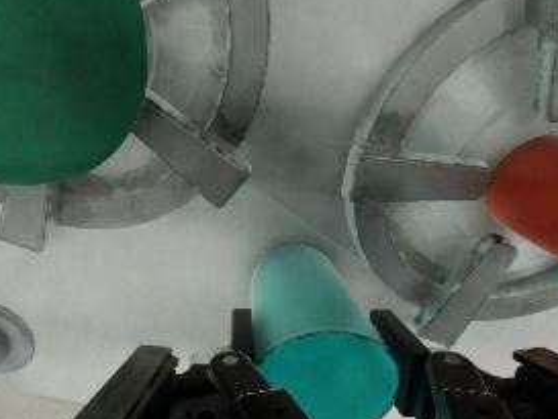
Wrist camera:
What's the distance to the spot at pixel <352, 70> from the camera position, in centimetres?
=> approx. 16.7 centimetres
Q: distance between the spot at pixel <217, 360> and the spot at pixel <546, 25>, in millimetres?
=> approx. 135 millimetres
